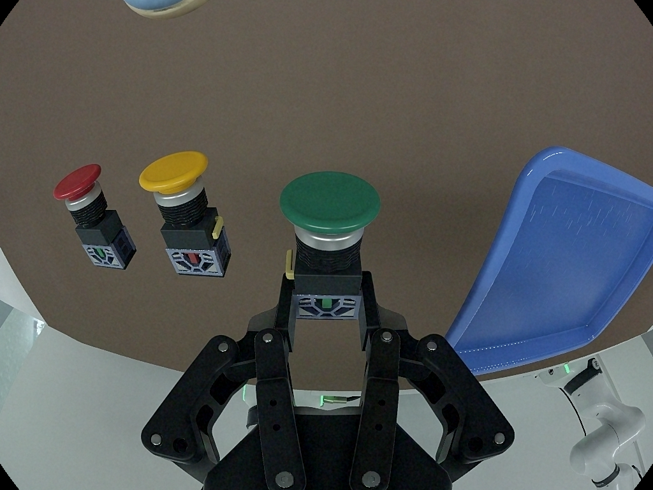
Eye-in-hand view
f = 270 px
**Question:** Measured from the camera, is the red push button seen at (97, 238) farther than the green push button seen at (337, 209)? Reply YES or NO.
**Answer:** YES

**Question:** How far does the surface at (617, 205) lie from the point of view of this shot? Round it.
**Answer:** 15 cm

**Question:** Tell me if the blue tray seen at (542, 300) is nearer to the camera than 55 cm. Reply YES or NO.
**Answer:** YES

